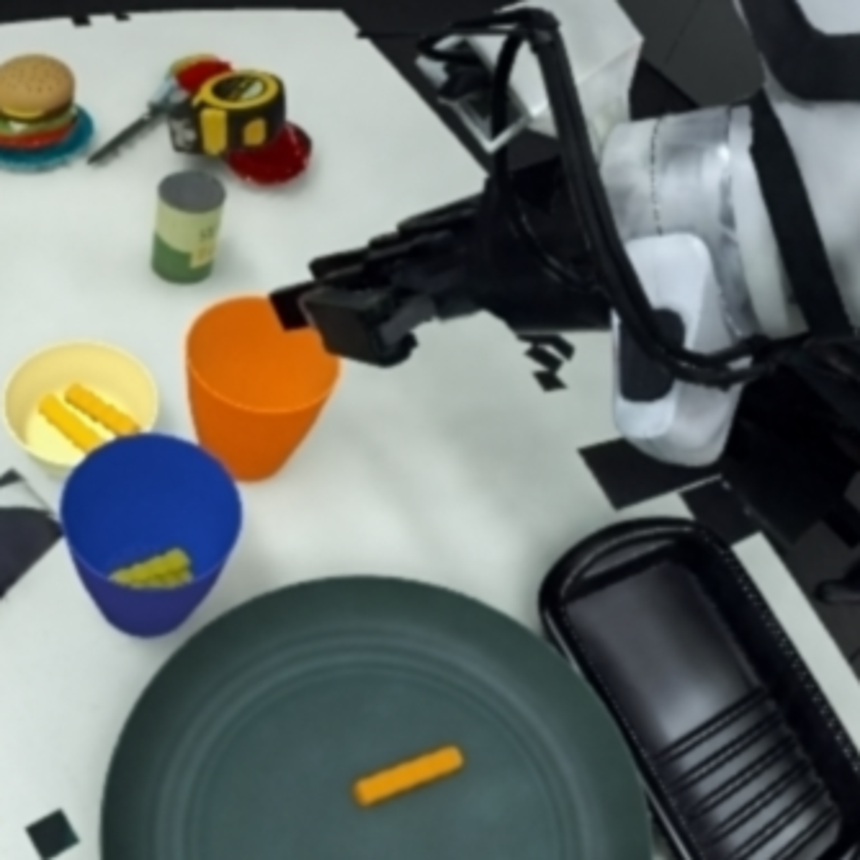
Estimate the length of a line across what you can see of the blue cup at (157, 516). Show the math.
True size ≈ 8.1 cm
Endpoints: (85, 589), (215, 458)
Size in pixels = sqrt((215 - 85)^2 + (589 - 458)^2) = 185 px
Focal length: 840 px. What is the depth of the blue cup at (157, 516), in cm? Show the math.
Distance = focal length * true size / size in pixels = 840 * 8.1 / 185 = 36.8 cm
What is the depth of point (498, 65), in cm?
21.1
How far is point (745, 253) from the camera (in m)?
0.25
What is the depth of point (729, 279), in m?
0.26
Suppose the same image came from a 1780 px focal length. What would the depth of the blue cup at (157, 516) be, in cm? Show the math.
Distance = focal length * true size / size in pixels = 1780 * 8.1 / 185 = 77.9 cm
